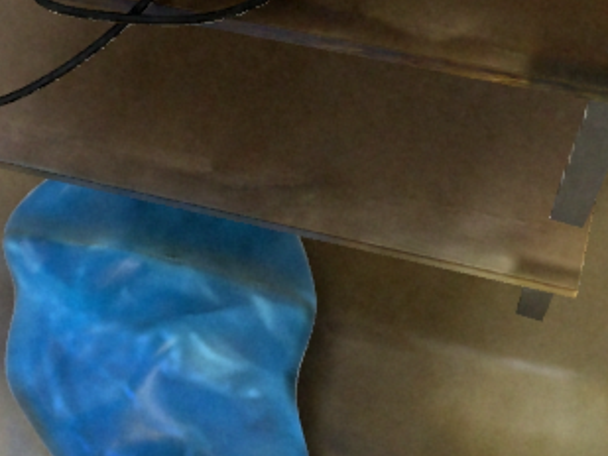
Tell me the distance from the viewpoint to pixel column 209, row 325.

By my estimate, pixel column 209, row 325 is 104.5 centimeters from the camera.

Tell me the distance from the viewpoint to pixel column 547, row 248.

By my estimate, pixel column 547, row 248 is 89.4 centimeters from the camera.

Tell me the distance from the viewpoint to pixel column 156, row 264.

By my estimate, pixel column 156, row 264 is 106.3 centimeters from the camera.

